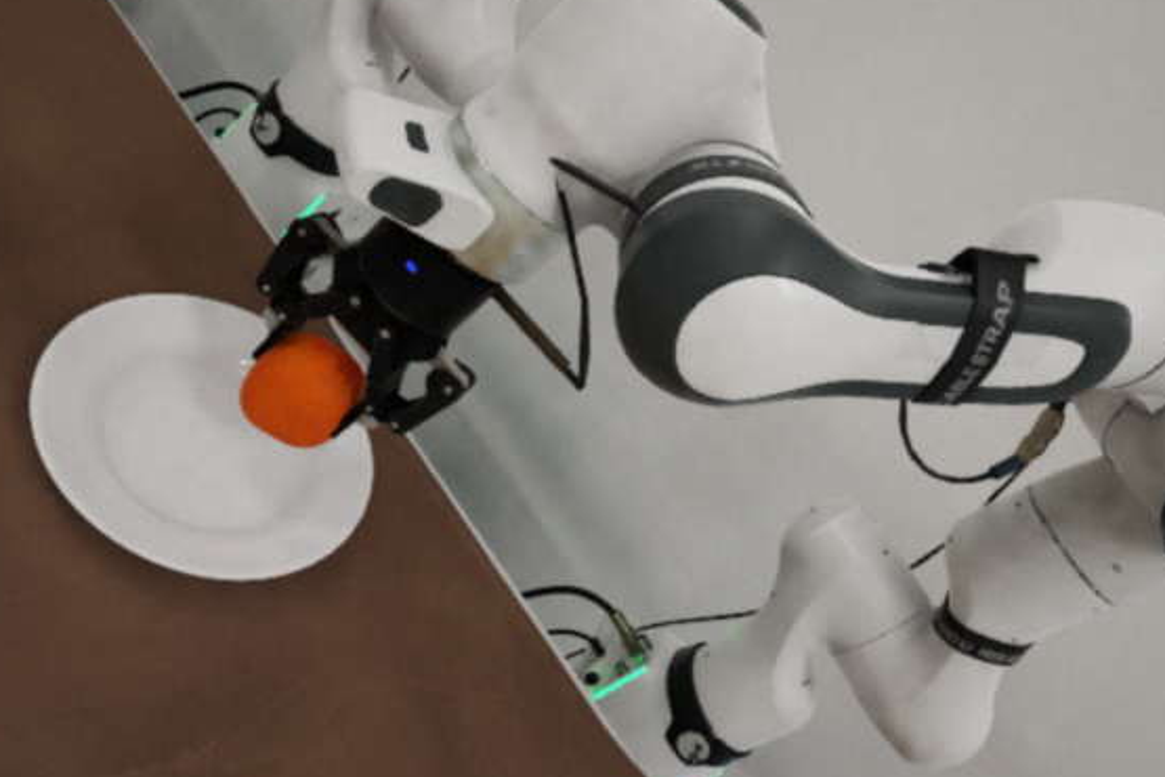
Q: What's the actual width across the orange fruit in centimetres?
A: 6.2 cm
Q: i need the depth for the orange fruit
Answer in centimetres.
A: 42.5 cm
